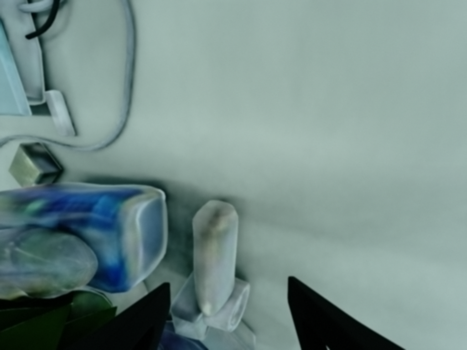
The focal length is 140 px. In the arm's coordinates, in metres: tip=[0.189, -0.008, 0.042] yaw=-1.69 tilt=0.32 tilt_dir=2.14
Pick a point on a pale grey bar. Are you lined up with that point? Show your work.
Pale grey bar: pixel (64, 117)
Where the gripper would land: (248, 217)
Error right in the picture ≈ -0.205 m
Error up in the picture ≈ 0.096 m
Picture right, in the arm's axes = (cos(yaw), sin(yaw)) = (cos(-1.69), sin(-1.69)) = (-0.119, -0.993)
Picture up, in the arm's axes = (-sin(yaw), cos(yaw)) = (0.993, -0.119)
Move = error right · picture right + error up · picture up = -0.205 · (-0.119, -0.993) + 0.096 · (0.993, -0.119) = (0.120, 0.192) m
Goal = tip + move = (0.189, -0.008) + (0.120, 0.192) = (0.309, 0.184) m
Distance to move = √(0.120² + 0.192²) = 0.226 m
Lined up (within 0.02 m)? 0.226 ≥ 0.02, so no
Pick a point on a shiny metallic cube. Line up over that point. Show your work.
Shiny metallic cube: pixel (34, 161)
Where the gripper would land: (248, 217)
Error right in the picture ≈ -0.258 m
Error up in the picture ≈ 0.047 m
Picture right, in the arm's axes = (cos(yaw), sin(yaw)) = (cos(-1.69), sin(-1.69)) = (-0.119, -0.993)
Picture up, in the arm's axes = (-sin(yaw), cos(yaw)) = (0.993, -0.119)
Move = error right · picture right + error up · picture up = -0.258 · (-0.119, -0.993) + 0.047 · (0.993, -0.119) = (0.077, 0.251) m
Goal = tip + move = (0.189, -0.008) + (0.077, 0.251) = (0.266, 0.243) m
Distance to move = √(0.077² + 0.251²) = 0.263 m
Lined up before moving (within 0.02 m)? 0.263 ≥ 0.02, so no
